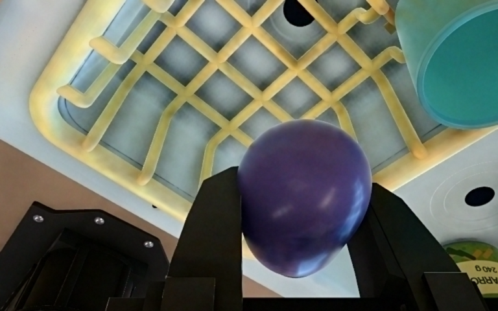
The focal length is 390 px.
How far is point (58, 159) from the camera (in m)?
0.17
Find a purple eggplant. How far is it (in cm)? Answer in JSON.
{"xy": [301, 198], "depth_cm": 9.7}
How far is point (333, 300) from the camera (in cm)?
9.5
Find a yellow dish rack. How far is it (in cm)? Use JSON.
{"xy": [85, 40], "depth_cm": 12.8}
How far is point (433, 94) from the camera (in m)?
0.13
